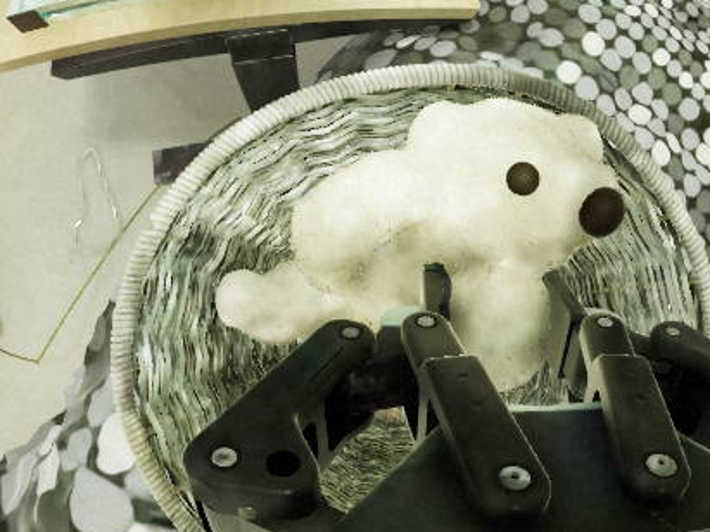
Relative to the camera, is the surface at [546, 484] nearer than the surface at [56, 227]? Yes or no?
Yes

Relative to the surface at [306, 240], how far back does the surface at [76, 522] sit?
0.298 meters

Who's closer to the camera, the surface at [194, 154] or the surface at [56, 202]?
The surface at [194, 154]

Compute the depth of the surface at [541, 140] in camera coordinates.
0.133 meters

